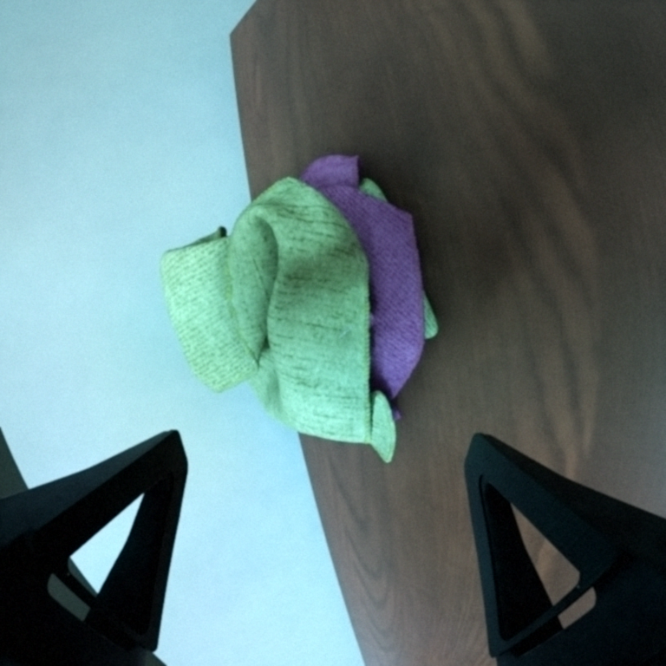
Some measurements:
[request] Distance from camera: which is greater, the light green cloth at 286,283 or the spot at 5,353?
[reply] The spot at 5,353
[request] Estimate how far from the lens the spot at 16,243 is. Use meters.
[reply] Roughly 0.225 meters
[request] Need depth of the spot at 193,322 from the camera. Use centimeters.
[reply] Roughly 21.5 centimeters
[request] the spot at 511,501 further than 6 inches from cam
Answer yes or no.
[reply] No
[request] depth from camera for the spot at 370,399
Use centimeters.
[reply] Roughly 20.6 centimeters
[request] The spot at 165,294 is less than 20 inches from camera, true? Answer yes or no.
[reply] Yes
